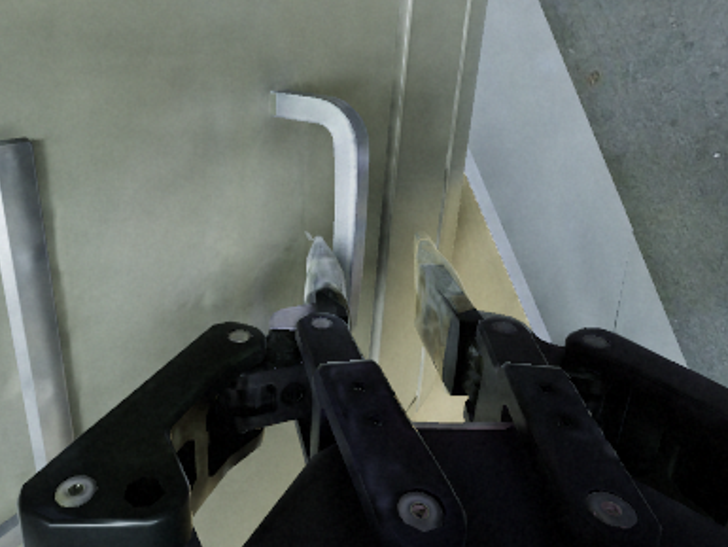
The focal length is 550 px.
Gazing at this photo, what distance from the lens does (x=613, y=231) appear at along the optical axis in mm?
919

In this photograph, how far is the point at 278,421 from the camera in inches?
4.83

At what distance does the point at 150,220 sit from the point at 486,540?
0.334 ft

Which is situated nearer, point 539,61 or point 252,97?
point 252,97

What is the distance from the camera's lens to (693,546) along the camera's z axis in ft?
0.273

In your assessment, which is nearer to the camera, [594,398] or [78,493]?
[78,493]

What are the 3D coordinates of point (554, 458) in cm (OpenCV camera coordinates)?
(2.7, 2.7, 8.6)

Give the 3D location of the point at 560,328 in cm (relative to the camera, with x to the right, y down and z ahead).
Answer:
(17.6, 4.8, 53.5)

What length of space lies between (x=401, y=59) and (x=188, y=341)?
16.2cm

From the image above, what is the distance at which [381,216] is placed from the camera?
279 mm

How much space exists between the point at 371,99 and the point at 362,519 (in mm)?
189

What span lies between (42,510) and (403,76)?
0.226 metres

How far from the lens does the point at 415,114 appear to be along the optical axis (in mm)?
274

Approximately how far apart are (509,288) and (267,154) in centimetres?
26.2

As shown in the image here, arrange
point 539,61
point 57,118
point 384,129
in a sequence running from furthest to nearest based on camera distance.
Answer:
1. point 539,61
2. point 384,129
3. point 57,118

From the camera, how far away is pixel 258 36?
15.5 cm

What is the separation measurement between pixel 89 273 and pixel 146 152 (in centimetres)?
3.2

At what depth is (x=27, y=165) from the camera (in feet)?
0.321

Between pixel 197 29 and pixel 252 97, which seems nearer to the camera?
pixel 197 29

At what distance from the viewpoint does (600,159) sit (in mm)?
1036

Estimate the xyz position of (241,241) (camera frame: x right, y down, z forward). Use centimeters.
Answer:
(-4.0, -1.0, 17.2)

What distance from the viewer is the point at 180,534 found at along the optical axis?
76mm

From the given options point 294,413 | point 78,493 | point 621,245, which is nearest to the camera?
point 78,493
